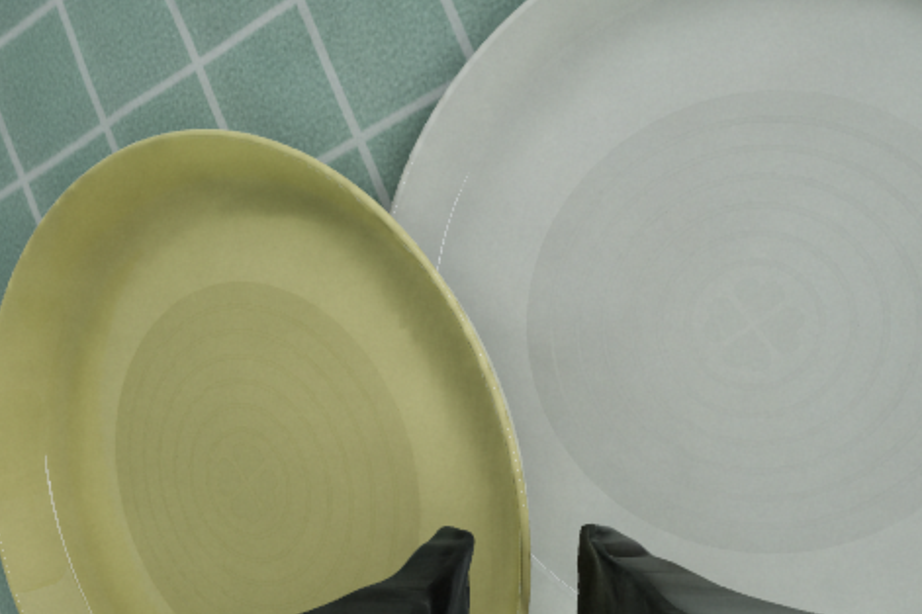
Aligning the TCP with the point at (51, 372) requires a shift to the left.
In the camera picture, the vertical way to aim at the point at (51, 372) is up.
The gripper's remaining advance to be level with the point at (51, 372) is 3 in.
